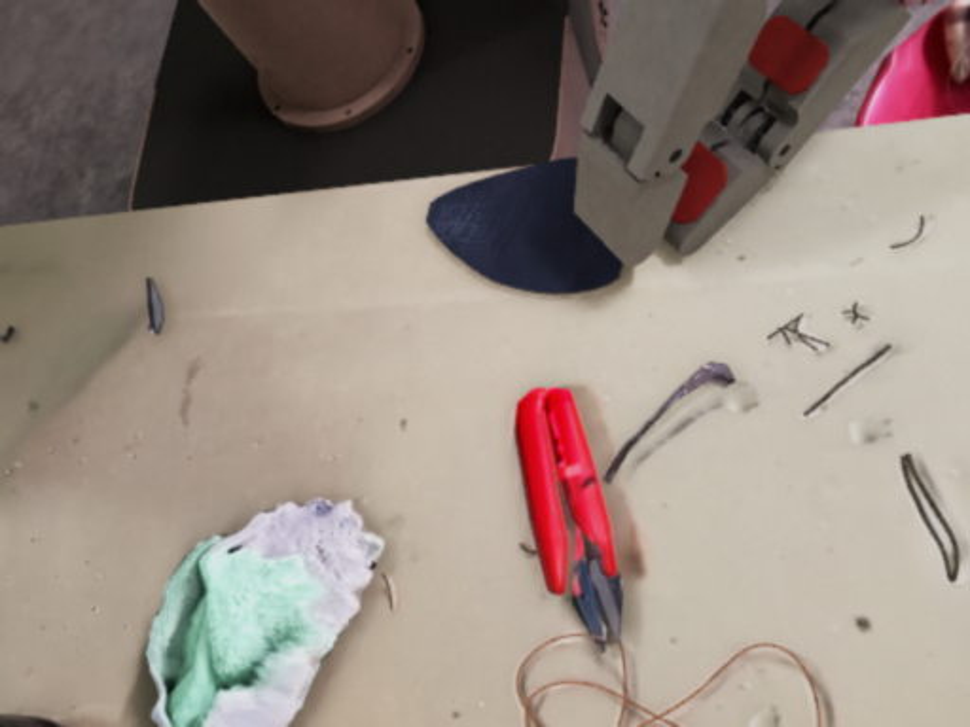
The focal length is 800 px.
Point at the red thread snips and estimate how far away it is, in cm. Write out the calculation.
Pixel: (559, 440)
Edge pixels: (530, 530), (606, 511)
Span in the image = √((606 − 530)² + (530 − 511)²) = 78 px
Physical span ≈ 3.2 cm
Depth = focal length × physical span ÷ span in the image = 800 × 3.2 ÷ 78 = 32.8 cm
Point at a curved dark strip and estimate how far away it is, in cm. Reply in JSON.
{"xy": [713, 368], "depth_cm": 33.2}
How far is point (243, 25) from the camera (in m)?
0.710
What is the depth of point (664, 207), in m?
0.308
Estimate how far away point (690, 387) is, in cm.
33.2
